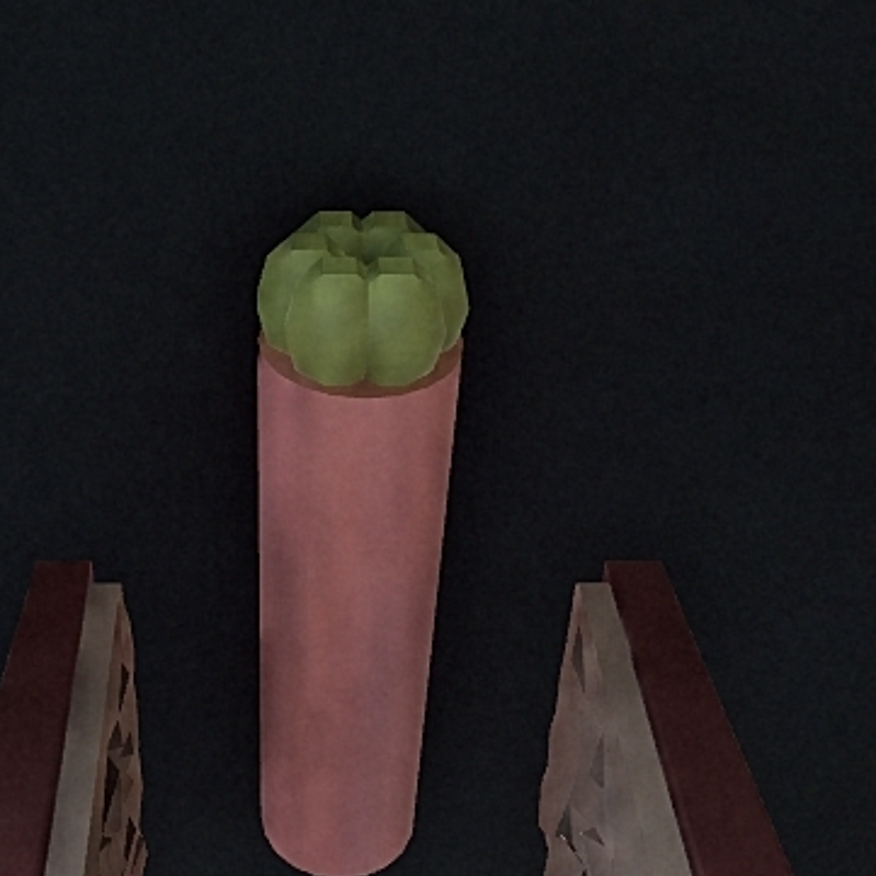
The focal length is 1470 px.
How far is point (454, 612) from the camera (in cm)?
11.9
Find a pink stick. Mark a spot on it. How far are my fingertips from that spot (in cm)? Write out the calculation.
Where the fingertips would meet: at (343, 701), depth ≈ 9.9 cm
Pink stick: at (338, 435), depth ≈ 9.1 cm
Forward = object depth - fingertip depth = 9.1 - 9.9 = -0.8 cm
Right of the fingertips ≈ -0.1 cm
Down from the fingertips ≈ -1.8 cm
Total distance = √(forward² + right² + down²) = √((-0.8)² + (-0.1)² + (-1.8)²) = 2.0 cm
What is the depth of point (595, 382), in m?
0.105
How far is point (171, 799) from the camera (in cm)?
13.2
